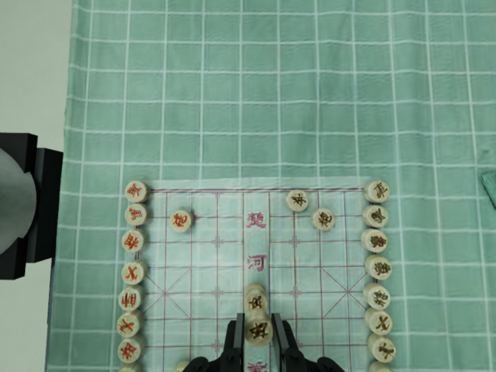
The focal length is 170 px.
Input: Camera distance of the xiangqi elephant @ (135,236), in inches? No need to be exact.
Output: 8 inches
Input: Which is closer: the xiangqi soldier @ (254,327), the xiangqi advisor @ (131,323)?
Output: the xiangqi soldier
Input: Edge to edge, how wide is the xiangqi cannon @ (184,218), in inches? No need to be exact.
Output: 1 inch
Input: So how far away from us is the xiangqi cannon @ (184,218) in this picture, in inches? No need to be exact.
Output: 8 inches
